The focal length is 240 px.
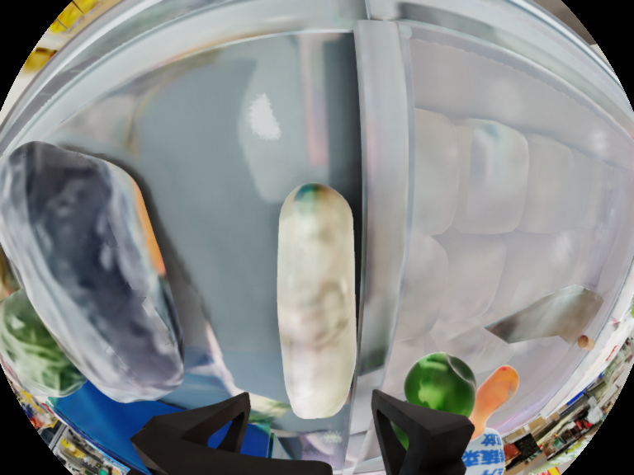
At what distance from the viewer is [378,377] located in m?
0.20

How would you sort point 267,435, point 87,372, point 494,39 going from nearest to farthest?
point 494,39 < point 87,372 < point 267,435

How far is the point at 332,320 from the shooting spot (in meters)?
0.13

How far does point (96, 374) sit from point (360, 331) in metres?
0.25

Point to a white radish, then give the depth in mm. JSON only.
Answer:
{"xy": [311, 224], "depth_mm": 112}

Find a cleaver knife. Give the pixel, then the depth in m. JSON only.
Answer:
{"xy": [562, 321], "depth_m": 0.195}

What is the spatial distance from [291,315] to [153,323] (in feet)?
0.35

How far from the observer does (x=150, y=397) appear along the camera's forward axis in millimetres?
157

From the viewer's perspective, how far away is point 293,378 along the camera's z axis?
15.5 cm

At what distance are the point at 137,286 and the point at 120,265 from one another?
0.066ft

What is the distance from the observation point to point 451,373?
0.16 metres

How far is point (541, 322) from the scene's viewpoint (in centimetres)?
19.0

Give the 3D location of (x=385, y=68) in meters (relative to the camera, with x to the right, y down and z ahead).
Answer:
(0.041, -0.101, 0.111)

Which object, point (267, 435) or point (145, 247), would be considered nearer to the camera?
point (145, 247)

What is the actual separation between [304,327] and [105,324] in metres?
0.15

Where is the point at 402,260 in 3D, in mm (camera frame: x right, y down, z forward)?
(59, 16, 156)

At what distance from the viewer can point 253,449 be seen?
226 millimetres

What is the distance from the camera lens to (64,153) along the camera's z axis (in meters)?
0.11

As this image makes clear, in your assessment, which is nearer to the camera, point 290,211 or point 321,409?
point 290,211
